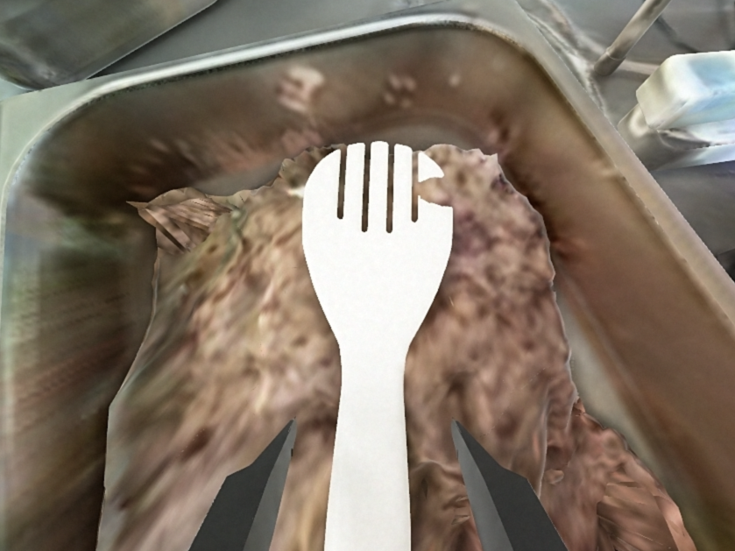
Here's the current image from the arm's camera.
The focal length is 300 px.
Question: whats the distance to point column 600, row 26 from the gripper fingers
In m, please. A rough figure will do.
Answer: 0.42 meters.

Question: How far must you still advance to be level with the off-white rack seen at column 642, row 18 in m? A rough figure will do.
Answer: 0.16 meters.

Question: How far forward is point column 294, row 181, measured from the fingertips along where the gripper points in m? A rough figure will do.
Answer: 0.12 meters.

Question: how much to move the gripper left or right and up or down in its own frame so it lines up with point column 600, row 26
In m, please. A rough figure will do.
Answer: Right: 0.23 meters, then up: 0.26 meters.

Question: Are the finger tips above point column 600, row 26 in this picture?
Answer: No.

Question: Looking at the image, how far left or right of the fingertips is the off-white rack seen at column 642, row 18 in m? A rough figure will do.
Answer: Right: 0.21 meters.

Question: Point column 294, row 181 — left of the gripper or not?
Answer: Yes.

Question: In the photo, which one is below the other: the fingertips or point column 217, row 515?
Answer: Point column 217, row 515.

